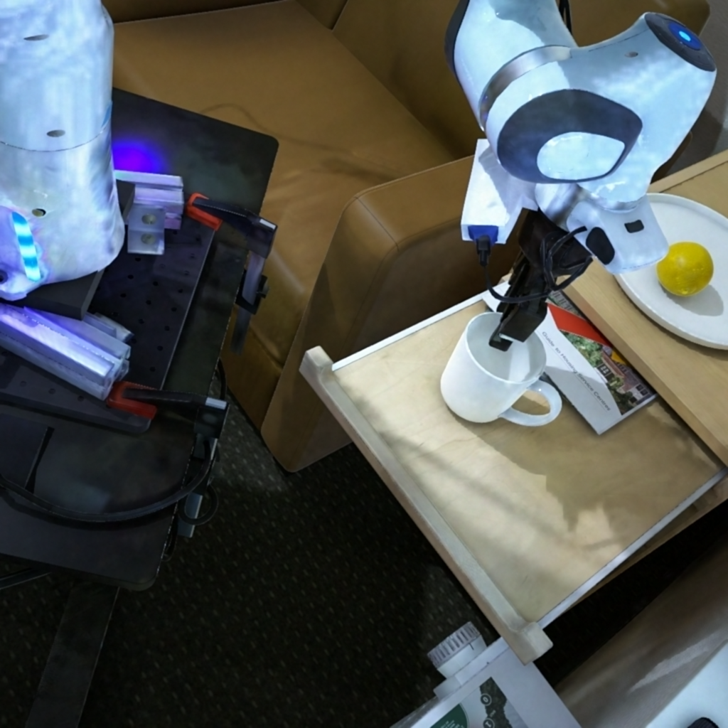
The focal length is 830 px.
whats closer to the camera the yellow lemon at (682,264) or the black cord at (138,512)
The black cord.
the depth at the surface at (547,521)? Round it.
88 cm.
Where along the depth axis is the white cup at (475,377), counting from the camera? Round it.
85 cm.
